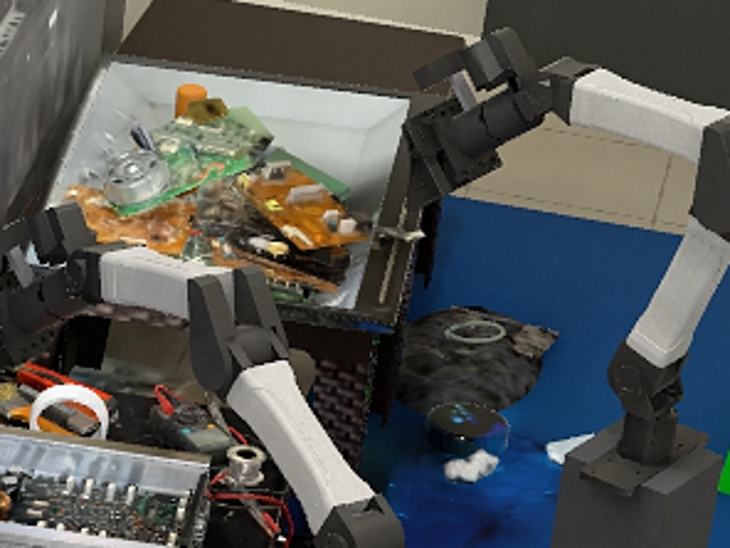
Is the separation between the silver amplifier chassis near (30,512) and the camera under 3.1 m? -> no
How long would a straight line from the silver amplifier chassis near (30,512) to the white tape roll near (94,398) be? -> 0.19 m
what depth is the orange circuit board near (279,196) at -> 5.12 m
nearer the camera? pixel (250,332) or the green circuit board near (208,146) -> pixel (250,332)
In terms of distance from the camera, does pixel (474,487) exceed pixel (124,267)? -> yes
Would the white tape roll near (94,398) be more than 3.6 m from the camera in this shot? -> yes
